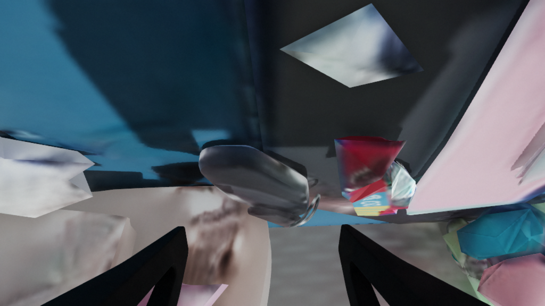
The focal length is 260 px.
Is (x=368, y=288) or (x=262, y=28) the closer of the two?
(x=262, y=28)

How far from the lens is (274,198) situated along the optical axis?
153mm

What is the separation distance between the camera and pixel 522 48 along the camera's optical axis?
7.5 cm

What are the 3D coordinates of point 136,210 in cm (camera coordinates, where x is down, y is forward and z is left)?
(3.8, 17.3, 9.0)

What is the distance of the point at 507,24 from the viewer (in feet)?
0.23

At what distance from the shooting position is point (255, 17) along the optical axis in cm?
6.8

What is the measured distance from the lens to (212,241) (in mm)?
161

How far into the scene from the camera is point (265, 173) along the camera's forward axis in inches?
5.04

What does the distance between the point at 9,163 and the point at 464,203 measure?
0.969 ft

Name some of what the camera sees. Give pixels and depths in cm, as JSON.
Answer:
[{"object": "crumpled white paper", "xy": [36, 190], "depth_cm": 12.5}, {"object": "white scrap", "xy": [355, 64], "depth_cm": 7.3}, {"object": "candy wrapper", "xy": [366, 154], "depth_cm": 10.6}]

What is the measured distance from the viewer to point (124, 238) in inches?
5.67

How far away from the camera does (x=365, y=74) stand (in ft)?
0.25

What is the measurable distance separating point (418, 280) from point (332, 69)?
6.0 cm

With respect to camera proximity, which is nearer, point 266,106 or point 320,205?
point 266,106

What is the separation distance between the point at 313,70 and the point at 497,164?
134mm

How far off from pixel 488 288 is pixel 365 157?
0.723 ft

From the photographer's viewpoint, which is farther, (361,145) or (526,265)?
(526,265)

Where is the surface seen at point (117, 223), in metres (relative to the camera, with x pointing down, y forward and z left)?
(0.038, 0.141, 0.084)
